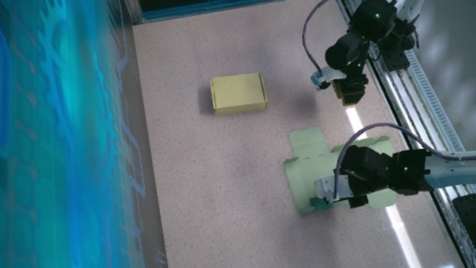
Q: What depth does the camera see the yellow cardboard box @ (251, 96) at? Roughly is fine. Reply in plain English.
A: Approximately 103 centimeters.
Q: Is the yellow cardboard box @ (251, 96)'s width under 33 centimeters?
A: Yes.
